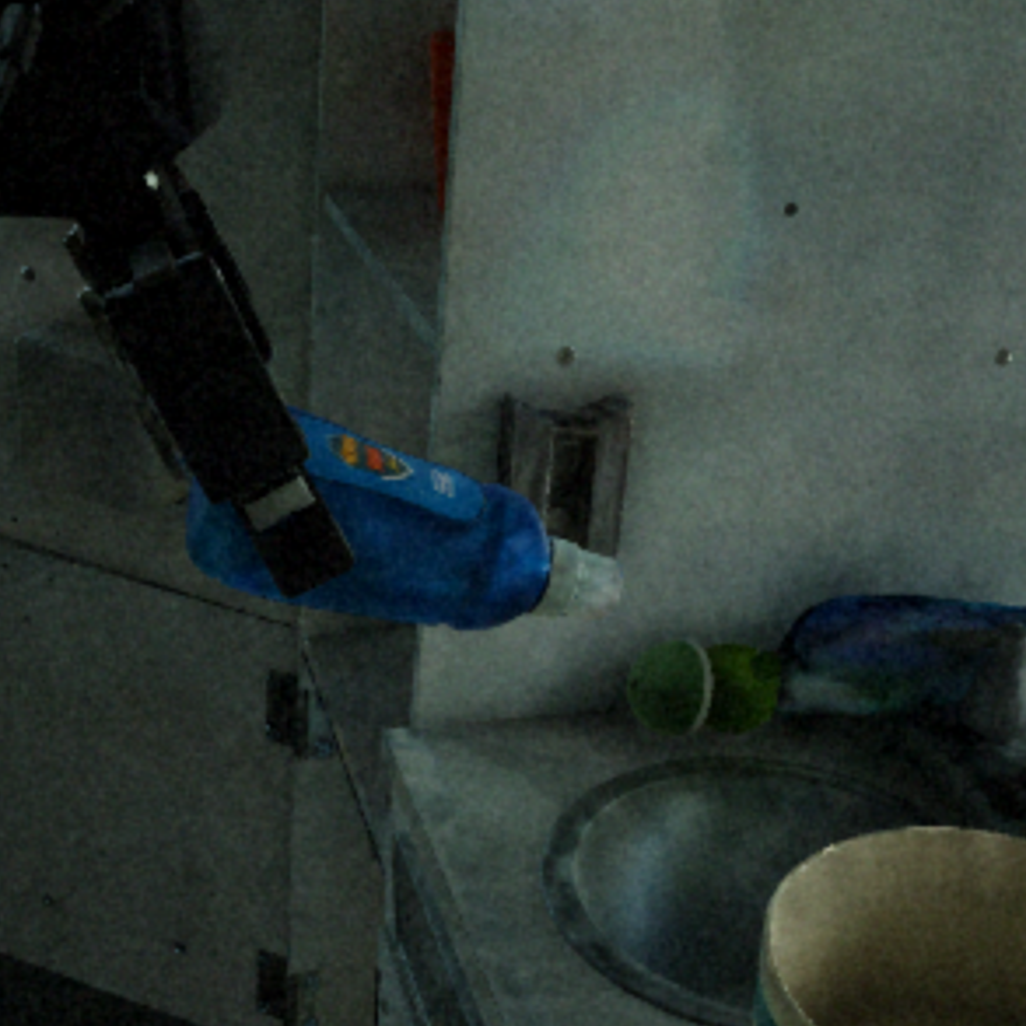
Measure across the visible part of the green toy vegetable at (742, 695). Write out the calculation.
True span ≈ 3.5 cm
Edges: (742, 644), (742, 731)
Span in the image = 731 − 644 = 87 px
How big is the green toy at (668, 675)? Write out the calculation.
True span ≈ 3.6 cm
Edges: (668, 641), (668, 734)
Span in the image = 734 − 641 = 93 px
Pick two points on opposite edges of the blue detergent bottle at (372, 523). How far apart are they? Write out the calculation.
True span ≈ 5.1 cm
Edges: (343, 612), (396, 452)
Span in the image = √((396 − 343)² + (612 − 452)²) = 169 px
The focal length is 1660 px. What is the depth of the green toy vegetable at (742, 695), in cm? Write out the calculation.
Distance from the camera = focal length × true span / span in the image = 1660 × 3.5 / 87 = 66.8 cm
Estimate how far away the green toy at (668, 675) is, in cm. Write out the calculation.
Distance from the camera = focal length × true span / span in the image = 1660 × 3.6 / 93 = 64.3 cm
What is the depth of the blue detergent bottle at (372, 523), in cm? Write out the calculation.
Distance from the camera = focal length × true span / span in the image = 1660 × 5.1 / 169 = 50.1 cm
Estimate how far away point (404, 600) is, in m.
0.472
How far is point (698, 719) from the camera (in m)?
0.654
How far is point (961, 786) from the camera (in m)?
0.640
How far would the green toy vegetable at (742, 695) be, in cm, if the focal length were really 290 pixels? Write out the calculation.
Distance from the camera = focal length × true span / span in the image = 290 × 3.5 / 87 = 11.7 cm
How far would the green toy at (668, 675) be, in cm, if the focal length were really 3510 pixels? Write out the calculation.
Distance from the camera = focal length × true span / span in the image = 3510 × 3.6 / 93 = 135.9 cm
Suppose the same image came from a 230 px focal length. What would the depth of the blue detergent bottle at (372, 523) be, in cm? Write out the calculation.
Distance from the camera = focal length × true span / span in the image = 230 × 5.1 / 169 = 6.9 cm
